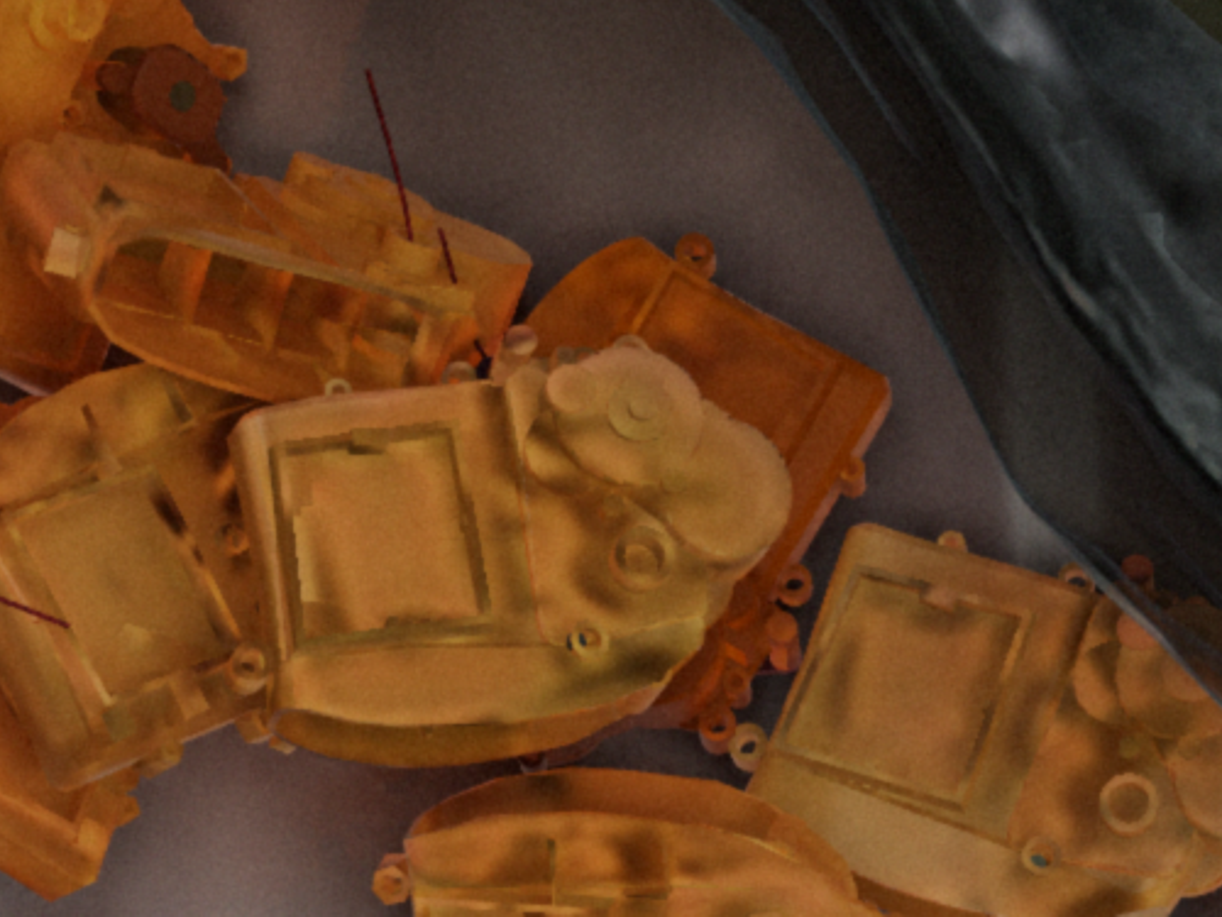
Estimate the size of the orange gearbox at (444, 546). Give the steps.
True span ≈ 9.7 cm
Opposite edges: (249, 546), (769, 546)
Span in the image = 769 - 249 = 520 px
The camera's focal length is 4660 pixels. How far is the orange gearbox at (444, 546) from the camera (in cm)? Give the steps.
Depth = focal length * true span / span in the image = 4660 * 9.7 / 520 = 86.9 cm
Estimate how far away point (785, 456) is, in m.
0.915
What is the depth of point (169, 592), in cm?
87.5
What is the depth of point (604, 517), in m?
0.872
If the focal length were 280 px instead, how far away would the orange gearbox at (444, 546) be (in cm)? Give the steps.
Depth = focal length * true span / span in the image = 280 * 9.7 / 520 = 5.2 cm
